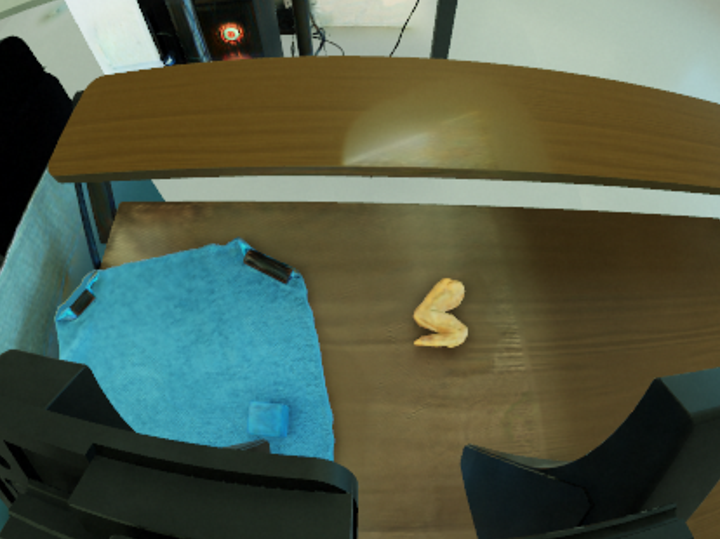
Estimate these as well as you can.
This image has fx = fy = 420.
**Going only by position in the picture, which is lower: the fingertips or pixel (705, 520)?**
Pixel (705, 520).

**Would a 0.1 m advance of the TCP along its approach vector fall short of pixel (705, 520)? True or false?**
False.

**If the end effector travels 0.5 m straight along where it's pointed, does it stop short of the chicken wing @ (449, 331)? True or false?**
False.

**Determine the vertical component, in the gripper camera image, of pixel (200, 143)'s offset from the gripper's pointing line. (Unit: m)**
up 0.085

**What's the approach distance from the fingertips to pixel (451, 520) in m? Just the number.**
0.091

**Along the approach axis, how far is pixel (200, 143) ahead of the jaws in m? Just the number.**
0.226

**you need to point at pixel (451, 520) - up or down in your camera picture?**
down

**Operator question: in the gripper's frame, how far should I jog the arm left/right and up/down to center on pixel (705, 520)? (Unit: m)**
right 0.362 / down 0.252

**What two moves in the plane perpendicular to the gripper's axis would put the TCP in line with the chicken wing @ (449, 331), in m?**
right 0.072 / down 0.081

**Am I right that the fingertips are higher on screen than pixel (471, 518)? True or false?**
True.

